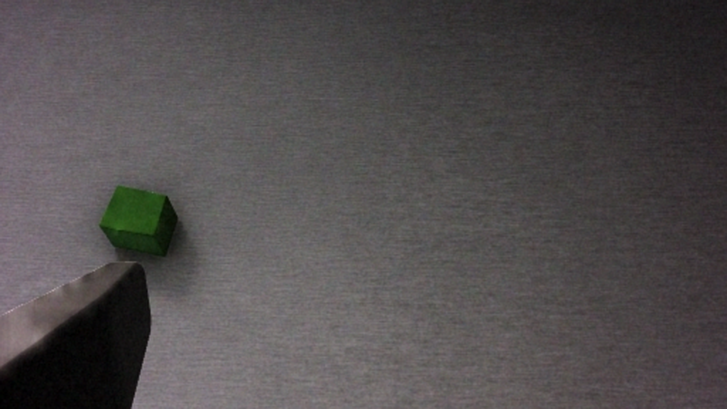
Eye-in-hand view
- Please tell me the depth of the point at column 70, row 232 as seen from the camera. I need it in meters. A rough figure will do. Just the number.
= 0.45
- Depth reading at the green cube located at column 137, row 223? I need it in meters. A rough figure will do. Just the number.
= 0.42
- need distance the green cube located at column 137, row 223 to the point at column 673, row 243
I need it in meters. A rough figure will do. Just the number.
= 0.28
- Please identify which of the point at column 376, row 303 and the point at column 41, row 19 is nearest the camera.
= point at column 376, row 303
